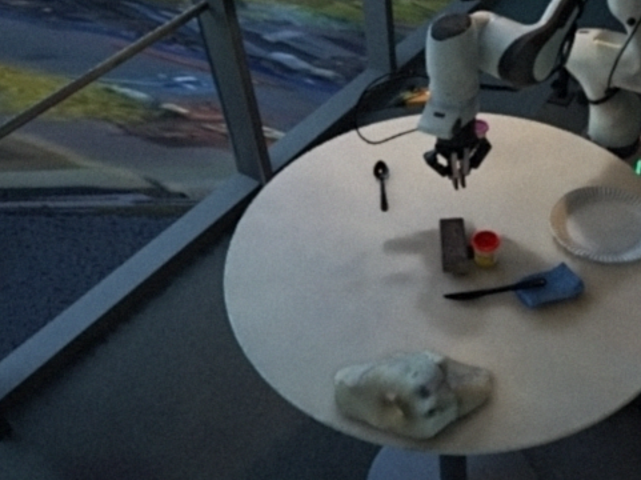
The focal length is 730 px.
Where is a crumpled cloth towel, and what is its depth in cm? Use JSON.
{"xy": [412, 383], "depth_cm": 115.2}
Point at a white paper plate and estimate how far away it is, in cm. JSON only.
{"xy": [615, 211], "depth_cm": 147.4}
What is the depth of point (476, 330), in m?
1.307
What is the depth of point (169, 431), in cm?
249.4
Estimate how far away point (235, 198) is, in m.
3.261
